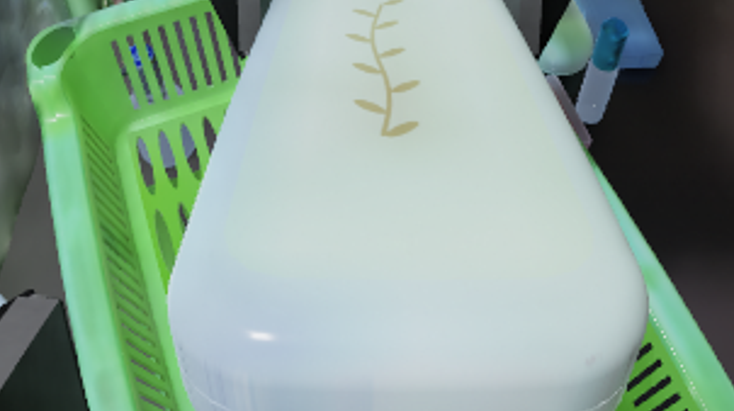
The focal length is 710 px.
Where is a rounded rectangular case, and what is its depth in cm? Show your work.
Location: (431, 237)
Edges: (192, 210), (612, 210)
Span in pixels = 612 − 192 = 420 px
True span ≈ 6.0 cm
Distance = focal length × true span / span in pixels = 710 × 6.0 / 420 = 10.1 cm
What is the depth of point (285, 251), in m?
0.09
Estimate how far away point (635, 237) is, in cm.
23.9
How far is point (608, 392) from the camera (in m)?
0.08
